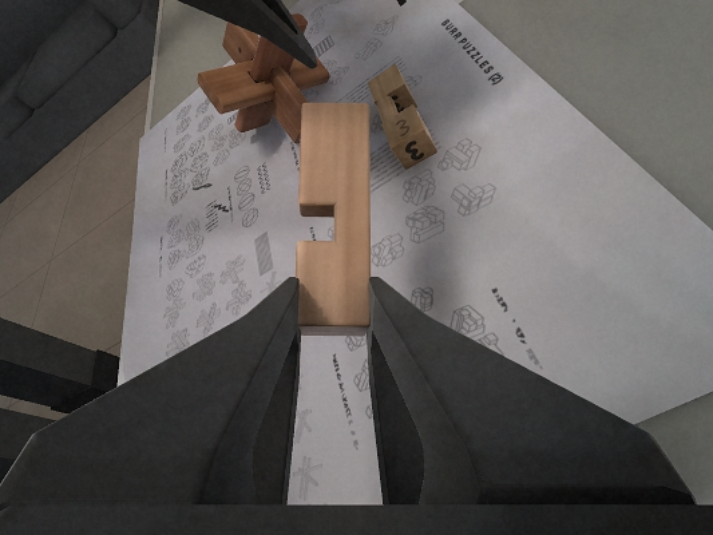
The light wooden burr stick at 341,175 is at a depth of 12 centimetres.
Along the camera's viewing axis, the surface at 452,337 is 7 centimetres out.
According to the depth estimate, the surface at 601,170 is 19 centimetres from the camera.
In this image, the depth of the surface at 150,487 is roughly 4 centimetres.
